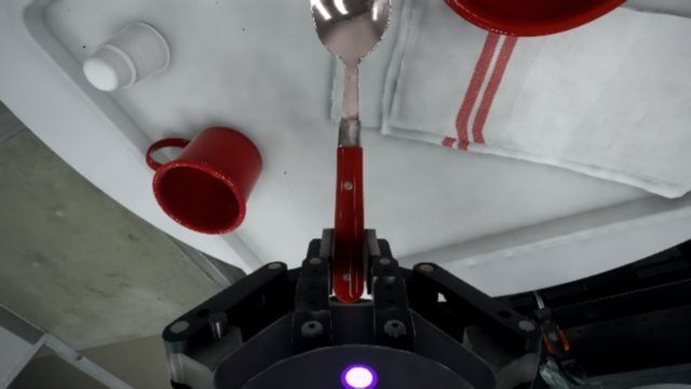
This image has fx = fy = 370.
### Quick check: the red mug at (x=227, y=182) wider than 7 cm?
Yep

### how far is the spoon at (x=369, y=23) from the red mug at (x=227, y=182) in real life
In cm, please. Number only.
20

### how far away is the red mug at (x=227, y=182) from the camera in this shot
In cm, please. Number only.
33

